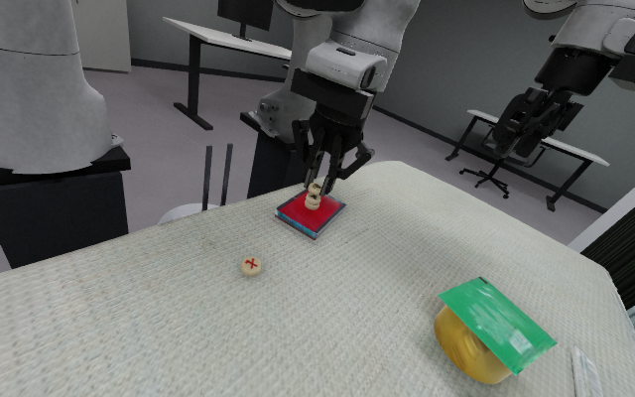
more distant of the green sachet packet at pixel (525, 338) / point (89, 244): Point (89, 244)
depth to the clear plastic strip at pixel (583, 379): 312 millimeters
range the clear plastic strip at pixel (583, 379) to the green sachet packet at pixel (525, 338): 126 millimeters
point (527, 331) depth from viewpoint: 285 millimeters
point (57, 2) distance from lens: 285 millimeters
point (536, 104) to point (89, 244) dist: 714 millimeters
